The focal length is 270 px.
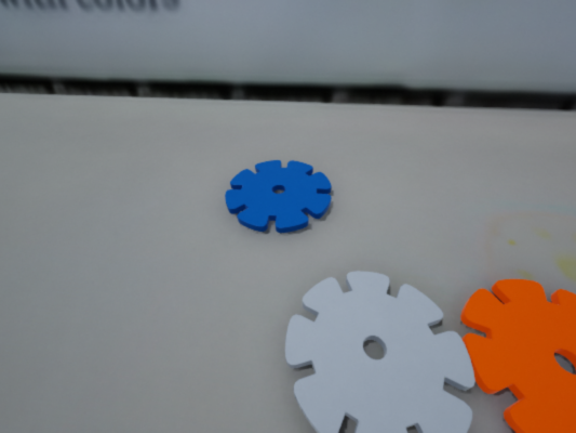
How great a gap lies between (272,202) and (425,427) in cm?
5.8

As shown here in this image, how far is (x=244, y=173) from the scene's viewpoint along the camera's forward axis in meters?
0.090

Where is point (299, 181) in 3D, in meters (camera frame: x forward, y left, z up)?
(0.086, -0.004, 0.012)

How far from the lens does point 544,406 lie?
42 mm

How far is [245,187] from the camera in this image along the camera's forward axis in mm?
84

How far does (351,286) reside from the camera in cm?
5.8

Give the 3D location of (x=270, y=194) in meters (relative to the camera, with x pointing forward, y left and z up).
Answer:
(0.082, 0.005, 0.007)

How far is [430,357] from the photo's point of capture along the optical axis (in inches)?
1.88

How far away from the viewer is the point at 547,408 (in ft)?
0.137

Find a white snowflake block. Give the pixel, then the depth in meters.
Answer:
(362, 389), 0.045 meters

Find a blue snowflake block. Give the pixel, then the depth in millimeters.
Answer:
[303, 198], 80 millimeters

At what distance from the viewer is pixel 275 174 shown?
0.291ft

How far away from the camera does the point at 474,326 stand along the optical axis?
0.172 ft

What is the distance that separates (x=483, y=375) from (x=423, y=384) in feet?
0.036

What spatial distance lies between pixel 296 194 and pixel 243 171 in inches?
0.86
